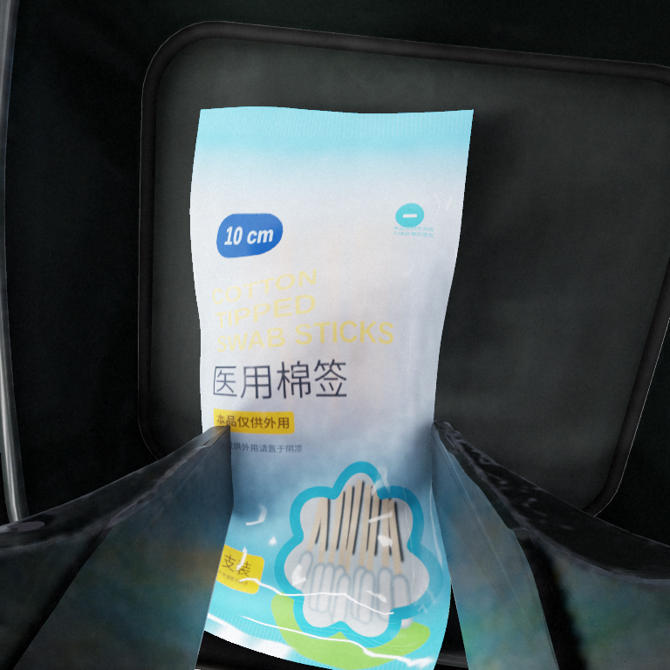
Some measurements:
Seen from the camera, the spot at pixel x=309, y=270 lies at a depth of 0.130 metres.
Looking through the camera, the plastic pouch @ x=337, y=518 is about 0.128 metres away.
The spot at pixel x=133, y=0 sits 0.157 metres from the camera.
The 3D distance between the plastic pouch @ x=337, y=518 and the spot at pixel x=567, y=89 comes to 0.187 metres.
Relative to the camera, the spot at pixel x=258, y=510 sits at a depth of 0.128 metres.
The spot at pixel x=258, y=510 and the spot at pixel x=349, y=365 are 0.052 metres apart.
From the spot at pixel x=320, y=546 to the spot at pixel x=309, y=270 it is 0.084 metres.
